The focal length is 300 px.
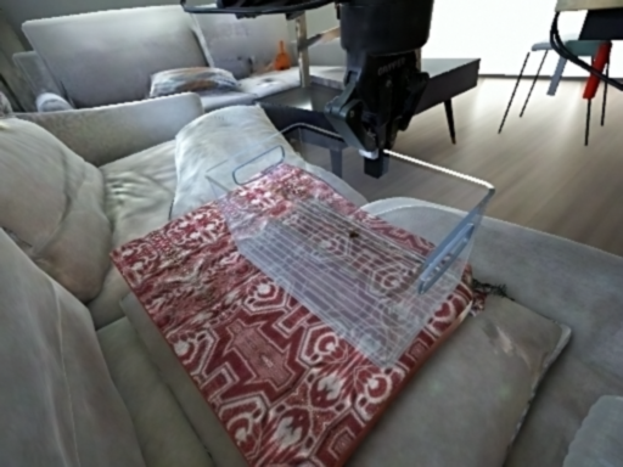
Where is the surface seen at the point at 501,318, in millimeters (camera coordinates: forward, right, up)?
(338, 212, -94)

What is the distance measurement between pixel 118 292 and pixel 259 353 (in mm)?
383

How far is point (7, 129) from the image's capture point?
2.172 ft

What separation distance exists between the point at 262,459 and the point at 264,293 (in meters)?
0.16

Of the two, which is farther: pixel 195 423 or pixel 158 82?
pixel 158 82

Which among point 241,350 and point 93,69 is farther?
point 93,69

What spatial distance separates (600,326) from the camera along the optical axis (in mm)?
355

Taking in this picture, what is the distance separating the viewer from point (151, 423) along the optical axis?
1.118 feet

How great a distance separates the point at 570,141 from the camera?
170.9 cm

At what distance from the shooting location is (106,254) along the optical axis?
0.63 meters

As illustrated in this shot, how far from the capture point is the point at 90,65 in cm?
162.7

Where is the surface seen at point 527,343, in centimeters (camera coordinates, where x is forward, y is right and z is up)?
(32.7, 23.3, -11.9)

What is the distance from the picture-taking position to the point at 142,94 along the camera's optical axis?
180.8 cm

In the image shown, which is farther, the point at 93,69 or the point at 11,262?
the point at 93,69

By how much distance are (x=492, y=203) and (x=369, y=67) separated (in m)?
1.30

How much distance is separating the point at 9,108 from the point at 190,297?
122.5 centimetres

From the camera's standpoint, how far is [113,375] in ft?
1.36
